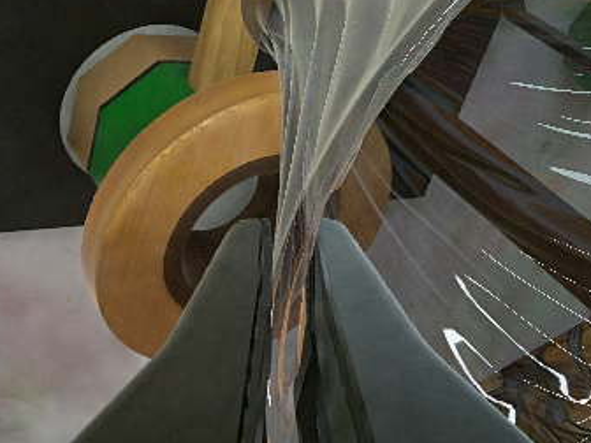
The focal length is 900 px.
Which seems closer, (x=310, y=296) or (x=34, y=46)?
(x=310, y=296)

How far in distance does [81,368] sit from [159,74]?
170mm

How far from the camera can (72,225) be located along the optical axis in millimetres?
341

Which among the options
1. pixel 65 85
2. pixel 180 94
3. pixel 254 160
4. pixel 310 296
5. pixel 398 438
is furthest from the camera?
pixel 65 85

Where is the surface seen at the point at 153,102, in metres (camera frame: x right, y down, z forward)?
(-0.044, -0.037, 0.280)

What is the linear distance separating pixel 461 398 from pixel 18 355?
33.6 cm

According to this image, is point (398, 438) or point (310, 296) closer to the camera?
point (398, 438)

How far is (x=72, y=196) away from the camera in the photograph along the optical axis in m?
0.33

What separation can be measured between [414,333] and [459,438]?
1.7 centimetres

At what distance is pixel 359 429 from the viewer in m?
0.07

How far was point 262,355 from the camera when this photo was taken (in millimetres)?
76

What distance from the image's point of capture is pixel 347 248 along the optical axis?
101 millimetres

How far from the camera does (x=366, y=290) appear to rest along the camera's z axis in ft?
0.29

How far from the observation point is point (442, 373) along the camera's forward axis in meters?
0.07

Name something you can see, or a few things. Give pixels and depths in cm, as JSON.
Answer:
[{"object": "stand", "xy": [7, 153], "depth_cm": 30.7}]

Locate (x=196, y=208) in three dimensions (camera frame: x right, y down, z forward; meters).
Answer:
(-0.028, -0.004, 0.251)

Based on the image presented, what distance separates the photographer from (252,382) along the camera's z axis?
0.07 metres

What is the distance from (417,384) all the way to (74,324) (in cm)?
33.0
